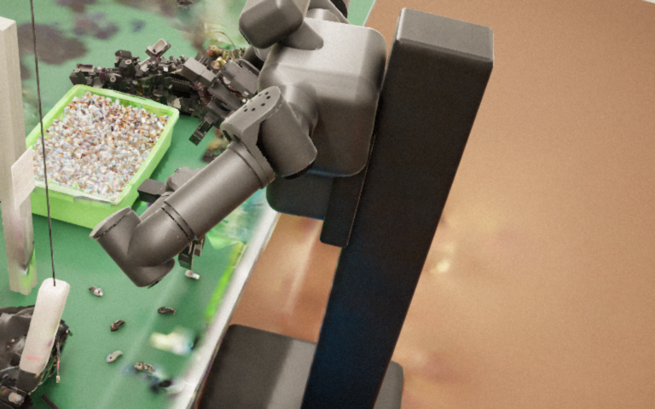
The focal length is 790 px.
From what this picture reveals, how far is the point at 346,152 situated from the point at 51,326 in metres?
0.589

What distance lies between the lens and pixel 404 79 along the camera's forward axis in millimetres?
1402

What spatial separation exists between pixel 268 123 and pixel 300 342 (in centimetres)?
122.2

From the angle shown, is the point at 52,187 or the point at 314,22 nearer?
the point at 314,22

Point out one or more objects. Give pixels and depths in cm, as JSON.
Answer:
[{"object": "green plastic bin", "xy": [83, 205], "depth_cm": 179.5}]

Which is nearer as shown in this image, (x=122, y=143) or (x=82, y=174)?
(x=82, y=174)

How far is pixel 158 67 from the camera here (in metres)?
2.210

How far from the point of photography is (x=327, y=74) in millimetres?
1389

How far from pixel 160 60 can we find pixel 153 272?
103.3 cm

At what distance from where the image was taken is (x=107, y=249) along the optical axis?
1.269 metres

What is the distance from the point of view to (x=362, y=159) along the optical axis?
1.478 metres

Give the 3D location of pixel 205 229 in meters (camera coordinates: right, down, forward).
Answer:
(-0.196, 0.041, 1.272)

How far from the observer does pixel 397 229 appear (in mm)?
1614

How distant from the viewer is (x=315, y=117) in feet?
4.544

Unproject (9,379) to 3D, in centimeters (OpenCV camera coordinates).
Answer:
(-55.2, 30.4, 137.2)

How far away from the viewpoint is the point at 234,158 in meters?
1.280

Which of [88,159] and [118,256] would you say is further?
[88,159]

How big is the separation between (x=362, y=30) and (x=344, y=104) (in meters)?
0.214
